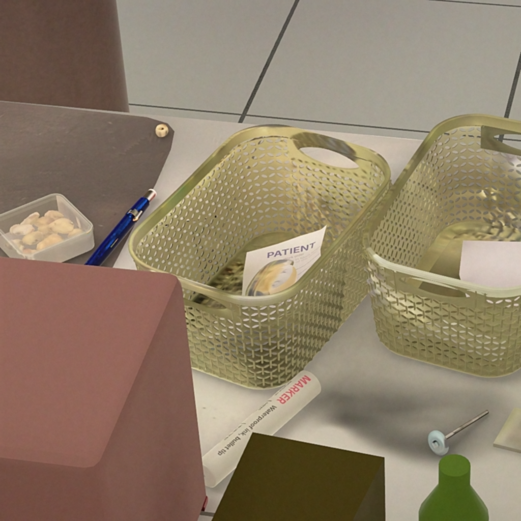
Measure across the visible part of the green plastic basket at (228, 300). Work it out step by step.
Actual size: about 13.8 cm
Edges: (196, 169), (345, 321)
Size in pixels = sqrt((345 - 196)^2 + (321 - 169)^2) = 213 px
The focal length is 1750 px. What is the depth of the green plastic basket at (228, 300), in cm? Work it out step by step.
Depth = focal length * actual size / size in pixels = 1750 * 13.8 / 213 = 113.4 cm
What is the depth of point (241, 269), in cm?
117.7
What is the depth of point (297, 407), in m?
1.054
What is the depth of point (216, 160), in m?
1.146
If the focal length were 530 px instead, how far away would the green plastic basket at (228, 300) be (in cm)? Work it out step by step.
Depth = focal length * actual size / size in pixels = 530 * 13.8 / 213 = 34.3 cm
